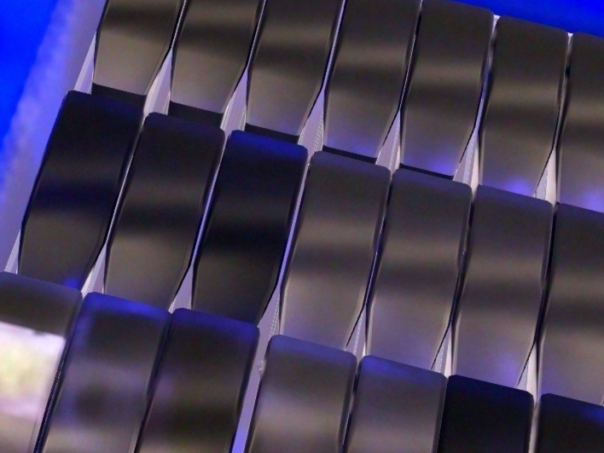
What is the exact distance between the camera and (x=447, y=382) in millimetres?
664

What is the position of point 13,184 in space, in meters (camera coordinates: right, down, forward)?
(-0.071, -0.010, 0.728)

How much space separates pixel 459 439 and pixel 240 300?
0.249 ft

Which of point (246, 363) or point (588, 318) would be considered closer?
point (246, 363)

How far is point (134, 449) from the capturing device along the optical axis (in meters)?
0.630

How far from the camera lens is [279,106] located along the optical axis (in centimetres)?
78.0

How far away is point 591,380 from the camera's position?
69.9cm

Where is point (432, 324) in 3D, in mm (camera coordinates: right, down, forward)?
(31, 23, 700)

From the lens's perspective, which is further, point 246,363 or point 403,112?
point 403,112

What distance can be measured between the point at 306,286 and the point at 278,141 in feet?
0.169

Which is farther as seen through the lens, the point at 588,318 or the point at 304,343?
the point at 588,318

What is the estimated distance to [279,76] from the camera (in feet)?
2.575

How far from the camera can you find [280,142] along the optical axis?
0.736m

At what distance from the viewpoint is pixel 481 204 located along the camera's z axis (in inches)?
28.83

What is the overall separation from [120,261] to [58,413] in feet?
0.244

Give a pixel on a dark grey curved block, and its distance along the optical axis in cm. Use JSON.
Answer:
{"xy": [13, 328], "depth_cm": 64.7}

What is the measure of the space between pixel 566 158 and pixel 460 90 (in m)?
0.034

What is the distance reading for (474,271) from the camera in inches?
27.99
